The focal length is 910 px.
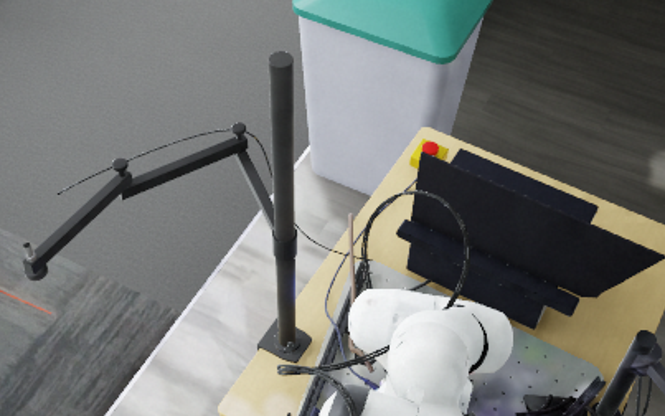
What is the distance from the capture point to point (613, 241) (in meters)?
1.597

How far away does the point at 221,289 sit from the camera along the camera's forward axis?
3003mm

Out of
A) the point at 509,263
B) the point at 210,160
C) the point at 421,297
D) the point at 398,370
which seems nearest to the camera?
the point at 398,370

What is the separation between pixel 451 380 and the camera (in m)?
1.124

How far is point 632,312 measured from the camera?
75.17 inches

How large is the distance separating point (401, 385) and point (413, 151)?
1.124 m

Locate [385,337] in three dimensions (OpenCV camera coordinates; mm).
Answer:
(80, 197, 1375)

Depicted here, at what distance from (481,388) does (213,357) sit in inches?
49.42

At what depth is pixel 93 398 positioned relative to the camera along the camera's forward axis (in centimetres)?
272.3

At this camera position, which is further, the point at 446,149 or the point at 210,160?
the point at 446,149

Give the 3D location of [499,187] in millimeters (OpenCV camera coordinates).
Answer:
(303, -37, 1654)

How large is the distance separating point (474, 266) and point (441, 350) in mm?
667

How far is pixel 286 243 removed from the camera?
155.0 centimetres

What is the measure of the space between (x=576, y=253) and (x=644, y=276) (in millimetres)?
388

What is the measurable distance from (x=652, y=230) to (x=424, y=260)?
21.82 inches

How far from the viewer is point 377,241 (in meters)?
2.012

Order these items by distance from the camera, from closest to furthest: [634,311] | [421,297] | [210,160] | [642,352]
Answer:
1. [421,297]
2. [642,352]
3. [210,160]
4. [634,311]

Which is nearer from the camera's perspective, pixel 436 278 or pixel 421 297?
pixel 421 297

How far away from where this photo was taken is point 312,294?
1917mm

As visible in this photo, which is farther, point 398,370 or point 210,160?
point 210,160

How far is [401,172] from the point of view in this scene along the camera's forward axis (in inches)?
84.52

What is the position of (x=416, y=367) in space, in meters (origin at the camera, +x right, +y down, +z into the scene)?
(0.105, 0.198, 1.126)

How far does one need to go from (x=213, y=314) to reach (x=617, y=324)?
143.9 centimetres
